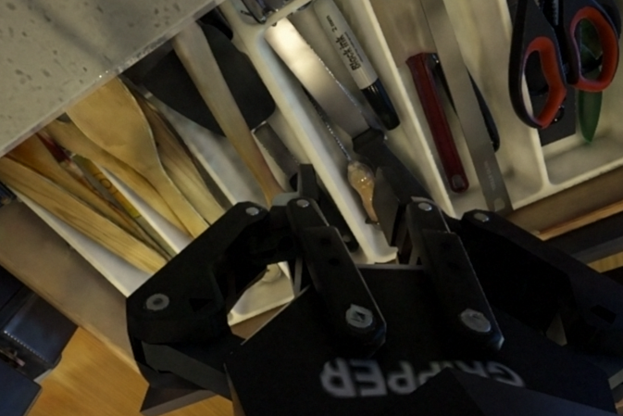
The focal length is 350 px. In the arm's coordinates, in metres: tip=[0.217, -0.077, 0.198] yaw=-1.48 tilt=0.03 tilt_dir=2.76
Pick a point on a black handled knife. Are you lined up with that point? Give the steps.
Black handled knife: at (299, 49)
Where the gripper would land: (317, 94)
Gap right in the picture ≈ -0.019 m
Gap up in the picture ≈ 0.040 m
Picture right, in the arm's axes = (cos(yaw), sin(yaw)) = (cos(-1.48), sin(-1.48)) = (0.091, -0.996)
Picture up, in the arm's axes = (-sin(yaw), cos(yaw)) = (0.996, 0.091)
Move = gap right × picture right + gap up × picture up = -0.019 × (0.091, -0.996) + 0.040 × (0.996, 0.091) = (0.038, 0.023) m
New position = tip + move = (0.217, -0.077) + (0.038, 0.023) = (0.255, -0.054) m
Length of the move = √(0.038² + 0.023²) = 0.044 m
Lined up (within 0.02 m)? 0.044 ≥ 0.02, so no
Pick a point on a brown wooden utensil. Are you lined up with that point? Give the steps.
Brown wooden utensil: at (56, 160)
Where the gripper would land: (317, 94)
Gap right in the picture ≈ -0.244 m
Gap up in the picture ≈ -0.061 m
Picture right, in the arm's axes = (cos(yaw), sin(yaw)) = (cos(-1.48), sin(-1.48)) = (0.091, -0.996)
Picture up, in the arm's axes = (-sin(yaw), cos(yaw)) = (0.996, 0.091)
Move = gap right × picture right + gap up × picture up = -0.244 × (0.091, -0.996) + (-0.061) × (0.996, 0.091) = (-0.083, 0.237) m
New position = tip + move = (0.217, -0.077) + (-0.083, 0.237) = (0.134, 0.160) m
Length of the move = √((-0.083)² + 0.237²) = 0.251 m
Lined up (within 0.02 m)? 0.251 ≥ 0.02, so no
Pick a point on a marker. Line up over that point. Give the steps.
Marker: at (373, 87)
Where the gripper would land: (317, 94)
Gap right in the picture ≈ 0.051 m
Gap up in the picture ≈ 0.009 m
Picture right, in the arm's axes = (cos(yaw), sin(yaw)) = (cos(-1.48), sin(-1.48)) = (0.091, -0.996)
Picture up, in the arm's axes = (-sin(yaw), cos(yaw)) = (0.996, 0.091)
Move = gap right × picture right + gap up × picture up = 0.051 × (0.091, -0.996) + 0.009 × (0.996, 0.091) = (0.014, -0.050) m
New position = tip + move = (0.217, -0.077) + (0.014, -0.050) = (0.231, -0.127) m
Length of the move = √(0.014² + (-0.050)²) = 0.052 m
Already lined up (within 0.02 m)? 0.052 ≥ 0.02, so no
